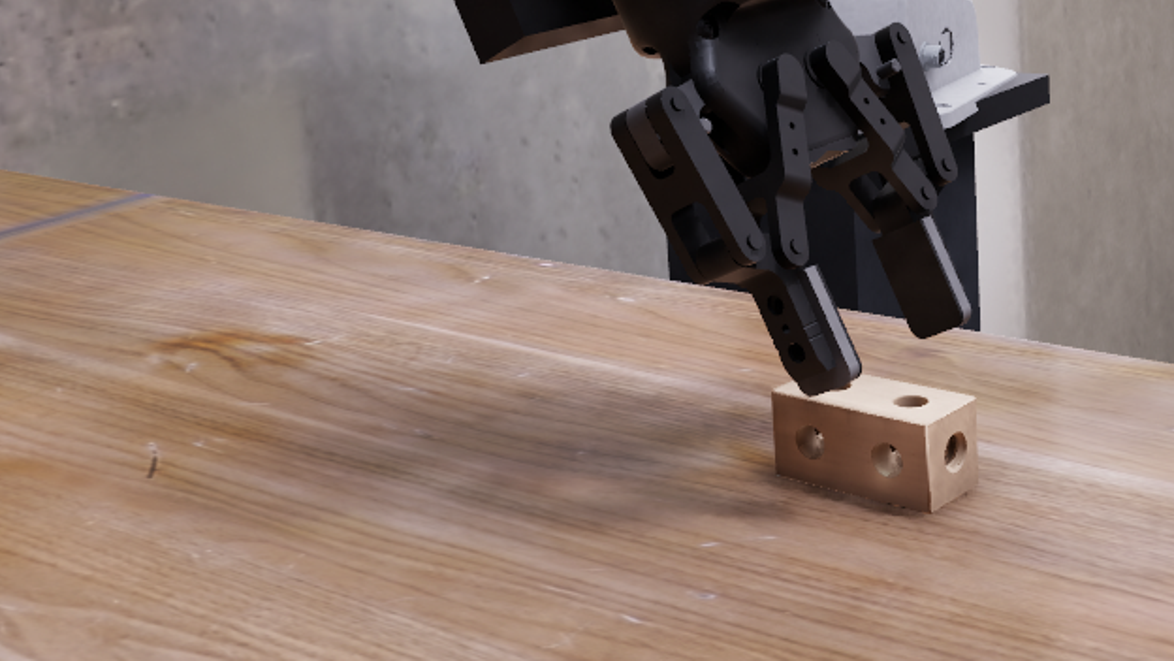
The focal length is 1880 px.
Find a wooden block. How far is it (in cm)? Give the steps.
Location: (917, 454)
Edge pixels: (773, 419), (978, 460)
Size in pixels = sqrt((978 - 773)^2 + (460 - 419)^2) = 209 px
Real size: about 6.8 cm
Depth = focal length * real size / size in pixels = 1880 * 6.8 / 209 = 61.2 cm
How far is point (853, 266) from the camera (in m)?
1.09
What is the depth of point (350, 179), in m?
1.53
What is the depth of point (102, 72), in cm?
135.2
